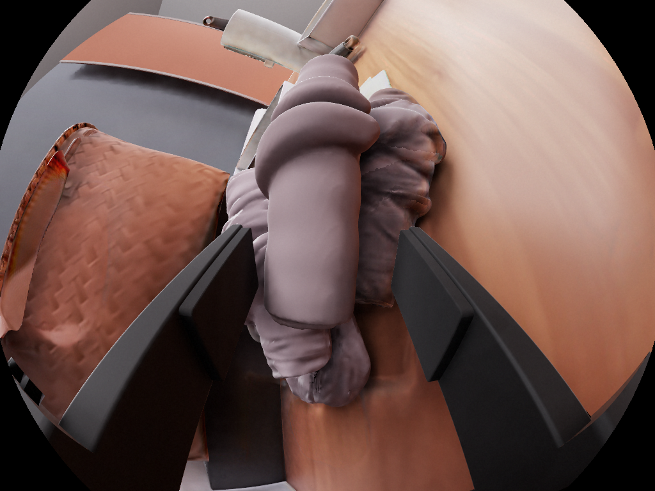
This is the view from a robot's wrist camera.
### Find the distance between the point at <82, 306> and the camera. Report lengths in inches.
About 3.5 in

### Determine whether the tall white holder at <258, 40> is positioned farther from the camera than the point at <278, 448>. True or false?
True

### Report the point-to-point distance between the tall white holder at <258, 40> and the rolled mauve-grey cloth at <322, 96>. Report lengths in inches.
About 13.2 in

